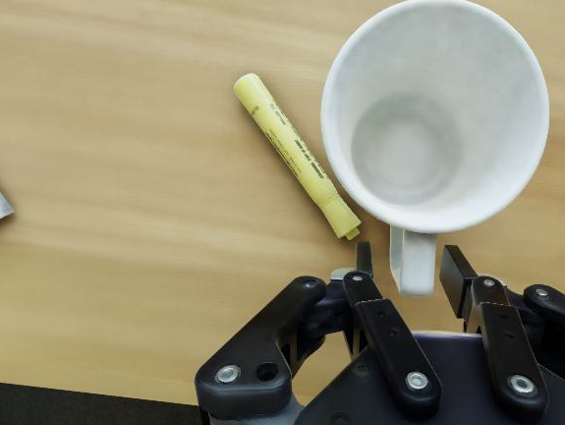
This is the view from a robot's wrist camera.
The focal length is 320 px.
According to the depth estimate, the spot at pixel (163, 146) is 24.8 cm from the camera.
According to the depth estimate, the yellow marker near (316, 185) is 20.7 cm from the camera.
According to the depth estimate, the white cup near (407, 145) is 20.5 cm from the camera.
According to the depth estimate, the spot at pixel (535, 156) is 11.4 cm from the camera.
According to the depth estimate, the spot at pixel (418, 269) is 13.4 cm from the camera.
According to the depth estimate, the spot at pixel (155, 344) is 25.1 cm from the camera.
